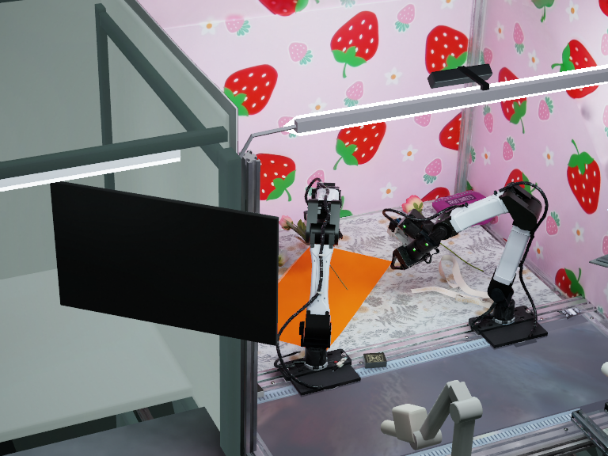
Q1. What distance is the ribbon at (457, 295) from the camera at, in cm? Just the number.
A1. 402

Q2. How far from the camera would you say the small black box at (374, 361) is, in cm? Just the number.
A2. 368

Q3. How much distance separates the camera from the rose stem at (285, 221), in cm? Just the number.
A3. 420

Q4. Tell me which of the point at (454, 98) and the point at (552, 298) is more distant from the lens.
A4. point at (552, 298)

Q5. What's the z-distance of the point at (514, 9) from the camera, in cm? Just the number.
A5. 411

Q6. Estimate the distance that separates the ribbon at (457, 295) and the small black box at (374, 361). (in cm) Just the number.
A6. 46

